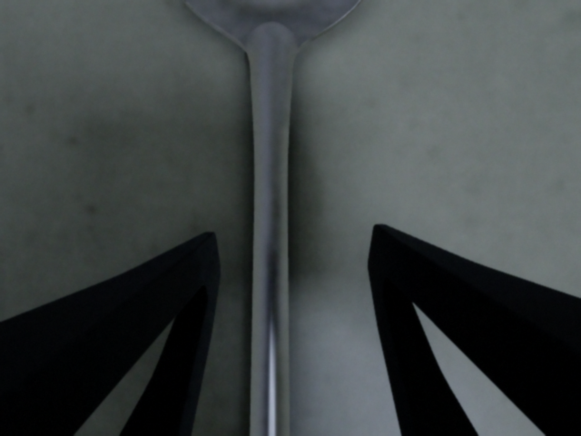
Query: At what distance from the camera does the metal spatula at column 261, row 30 appear?
(A) 0.109 meters
(B) 0.041 meters
(C) 0.025 meters
(D) 0.067 meters
Result: (A)
Query: How far away from the viewer does pixel column 162, row 207 sit?
(A) 0.260 meters
(B) 0.120 meters
(C) 1.232 meters
(D) 0.566 meters
Result: (B)
Query: So how far away from us is pixel column 316, row 91 in this picture?
(A) 0.071 meters
(B) 0.122 meters
Result: (B)
Query: what's the real distance pixel column 162, row 207 to the metal spatula at column 261, row 30
(A) 0.037 meters
(B) 0.072 meters
(C) 0.138 meters
Result: (B)
